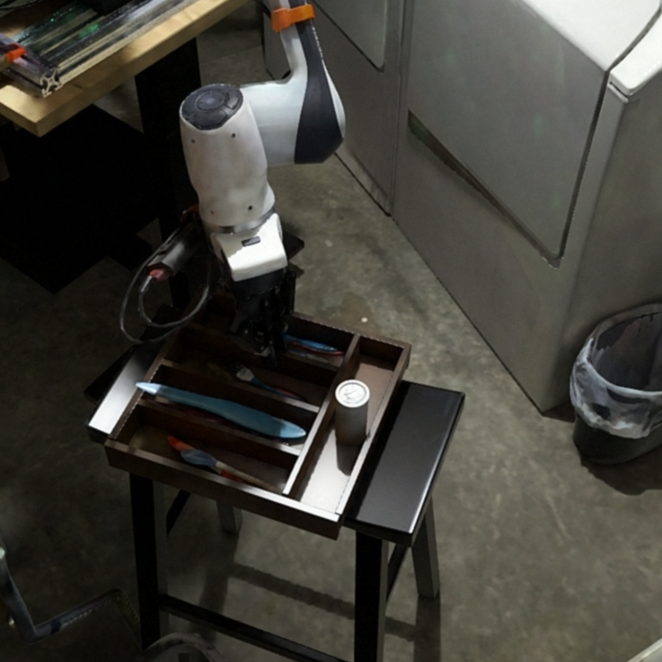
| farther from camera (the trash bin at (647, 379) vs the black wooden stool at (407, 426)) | The trash bin |
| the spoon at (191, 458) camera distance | 1.27 m |
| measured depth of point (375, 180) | 2.56 m |
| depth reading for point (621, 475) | 2.09 m |
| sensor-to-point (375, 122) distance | 2.45 m |
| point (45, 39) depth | 1.60 m |
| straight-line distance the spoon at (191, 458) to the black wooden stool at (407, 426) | 0.28 m |
